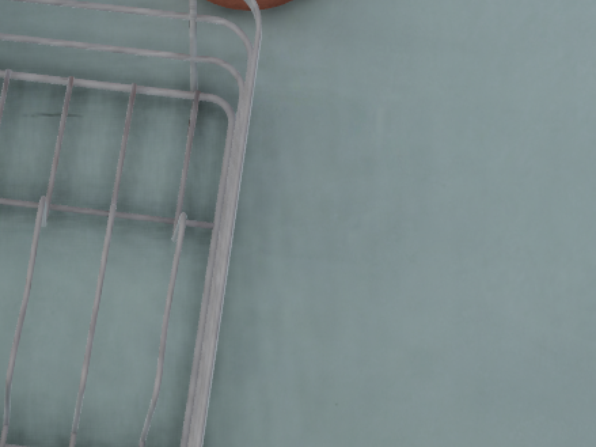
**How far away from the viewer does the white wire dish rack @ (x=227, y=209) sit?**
about 71.1 centimeters

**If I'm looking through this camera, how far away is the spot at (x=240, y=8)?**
about 83.2 centimeters

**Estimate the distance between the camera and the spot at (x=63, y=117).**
about 79.3 centimeters

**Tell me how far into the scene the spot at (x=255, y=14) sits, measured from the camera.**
about 70.4 centimeters

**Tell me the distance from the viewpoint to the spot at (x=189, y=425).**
about 74.6 centimeters

